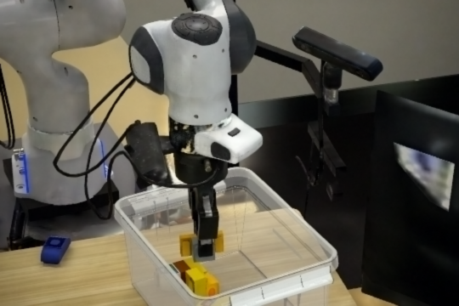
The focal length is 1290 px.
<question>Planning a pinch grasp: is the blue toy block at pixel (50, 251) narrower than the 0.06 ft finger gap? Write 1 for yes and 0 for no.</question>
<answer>0</answer>
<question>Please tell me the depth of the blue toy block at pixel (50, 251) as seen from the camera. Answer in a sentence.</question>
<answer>That's 6.9 ft.</answer>
